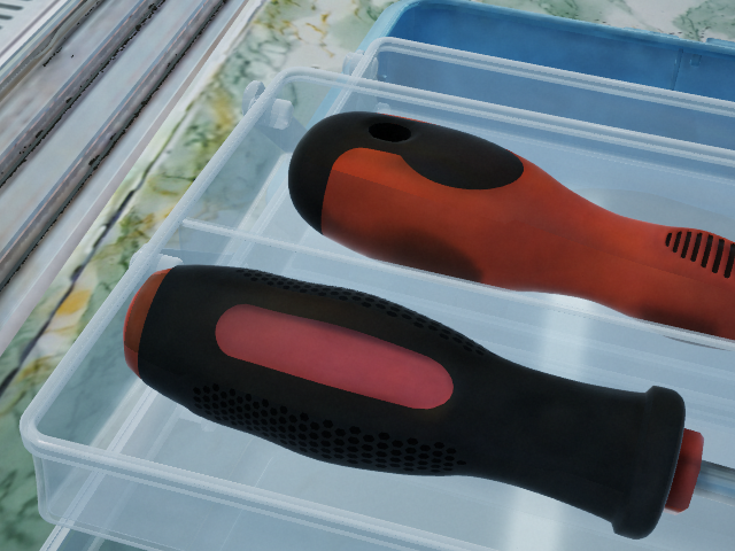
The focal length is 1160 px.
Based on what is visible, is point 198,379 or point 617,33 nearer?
point 198,379

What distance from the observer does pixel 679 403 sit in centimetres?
18.8

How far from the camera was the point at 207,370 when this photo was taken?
7.63 inches

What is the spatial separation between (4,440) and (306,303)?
0.195 metres

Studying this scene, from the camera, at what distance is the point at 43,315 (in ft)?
1.315

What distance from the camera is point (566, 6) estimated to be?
60.3 centimetres

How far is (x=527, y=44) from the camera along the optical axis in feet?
1.447

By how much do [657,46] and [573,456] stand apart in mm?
275

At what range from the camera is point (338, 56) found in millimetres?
551

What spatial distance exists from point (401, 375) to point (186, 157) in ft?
1.011

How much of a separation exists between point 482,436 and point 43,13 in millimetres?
447

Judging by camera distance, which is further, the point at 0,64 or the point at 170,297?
the point at 0,64

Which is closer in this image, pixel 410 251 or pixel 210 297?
pixel 210 297

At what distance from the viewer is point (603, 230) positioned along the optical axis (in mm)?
230

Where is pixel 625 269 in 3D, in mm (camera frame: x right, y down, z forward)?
(50, -1, 227)

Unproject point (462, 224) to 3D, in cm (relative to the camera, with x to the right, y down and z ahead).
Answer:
(1.9, -1.0, 22.8)

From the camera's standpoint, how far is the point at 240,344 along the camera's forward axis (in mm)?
193

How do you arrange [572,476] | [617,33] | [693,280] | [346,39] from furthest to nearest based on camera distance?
[346,39], [617,33], [693,280], [572,476]

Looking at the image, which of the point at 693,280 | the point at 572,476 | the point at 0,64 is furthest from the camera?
the point at 0,64

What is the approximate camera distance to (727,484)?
0.621ft

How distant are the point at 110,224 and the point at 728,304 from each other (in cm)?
27.7

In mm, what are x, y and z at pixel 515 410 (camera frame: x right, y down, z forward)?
(24, 22, 189)
